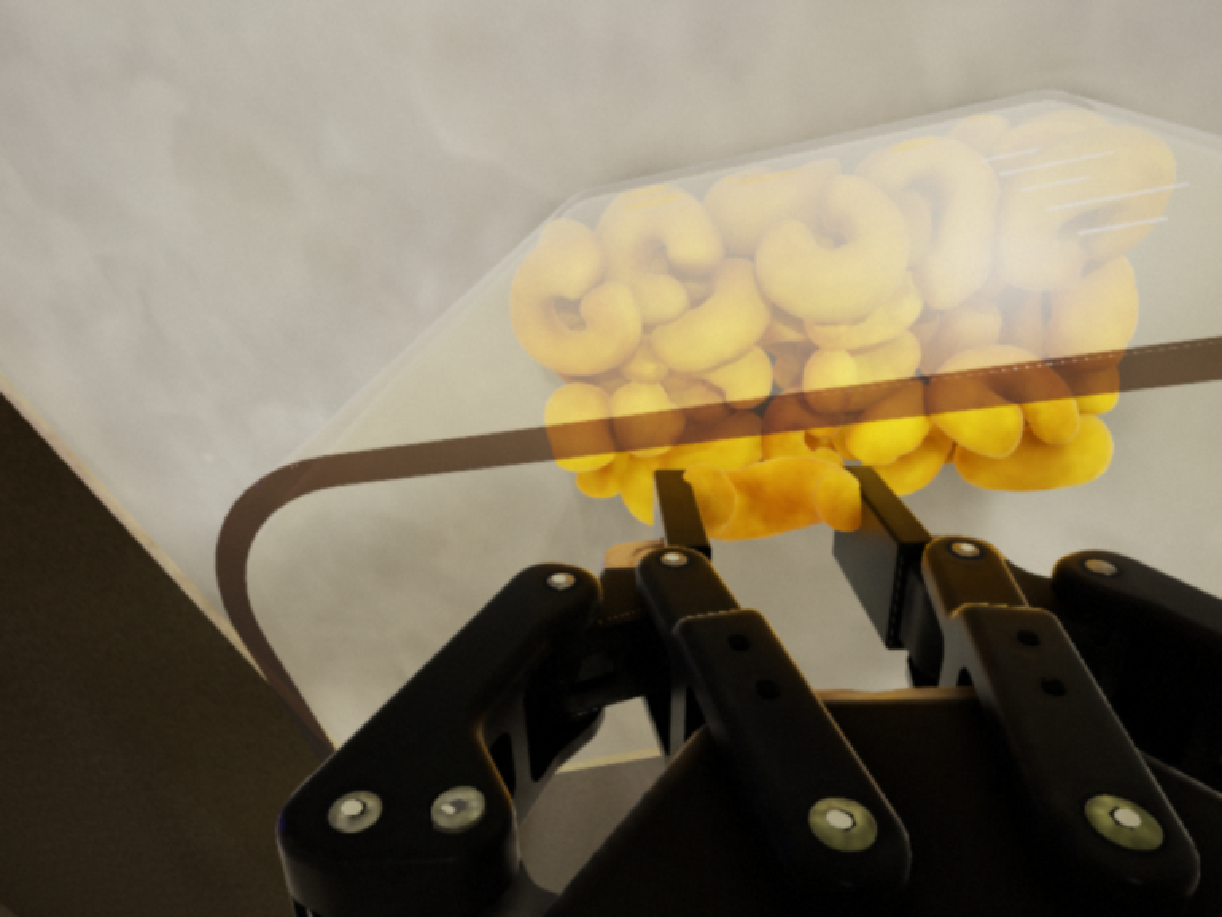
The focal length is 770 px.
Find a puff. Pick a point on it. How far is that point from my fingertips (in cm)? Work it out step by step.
Where the fingertips would meet: at (763, 507), depth ≈ 17.0 cm
Puff: at (739, 503), depth ≈ 16.7 cm
Forward = object depth - fingertip depth = 16.7 - 17.0 = -0.3 cm
Right of the fingertips ≈ -0.6 cm
Down from the fingertips ≈ -0.1 cm
Total distance = sqrt(forward^2 + right^2 + down^2) = sqrt((-0.3)^2 + (-0.6)^2 + (-0.1)^2) = 0.7 cm
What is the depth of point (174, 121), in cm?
22.4
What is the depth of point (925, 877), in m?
0.072
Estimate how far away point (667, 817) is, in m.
0.079
